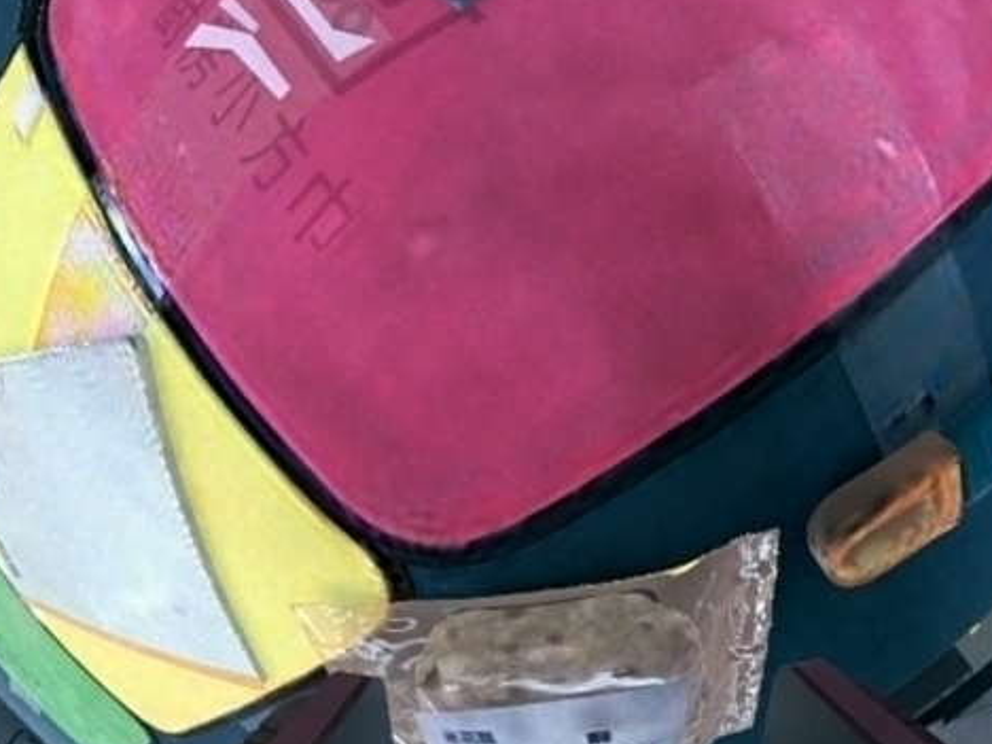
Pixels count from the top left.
### How much approach distance remains between the fingertips and the clear bagged package near <590, 692>?
A. 9.1 centimetres
B. 4.9 centimetres
B

### Gripper-frame vertical error to the green towel near <117, 730>?
A. 20.3 centimetres up
B. 20.3 centimetres down
B

### For the fingers to point straight at the pink towel near <314, 124>, how much horizontal and vertical travel is needed?
A. 6.2 centimetres left and 11.9 centimetres down
B. 6.2 centimetres right and 11.9 centimetres up
C. 6.2 centimetres right and 11.9 centimetres down
D. 6.2 centimetres left and 11.9 centimetres up
D

### pointing at the white notebook near <104, 533>: required horizontal and vertical move
A. 18.1 centimetres right and 0.1 centimetres up
B. 18.1 centimetres left and 0.1 centimetres up
B

### Which way is the clear bagged package near <590, 692> from the fingertips, left or right, and how far?
0.5 centimetres right

### From the camera's perspective on the wrist, up or down to point at the spot at pixel <929, 263>?
A. down
B. up
B

